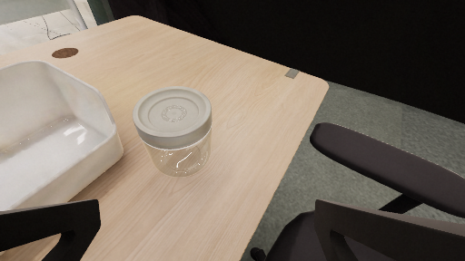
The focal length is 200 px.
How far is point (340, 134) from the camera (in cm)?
36.1
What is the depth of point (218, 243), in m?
0.20
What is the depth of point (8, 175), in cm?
23.3
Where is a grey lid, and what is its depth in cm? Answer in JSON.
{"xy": [170, 110], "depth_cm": 21.4}
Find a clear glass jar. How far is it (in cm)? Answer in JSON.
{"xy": [192, 153], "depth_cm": 20.9}
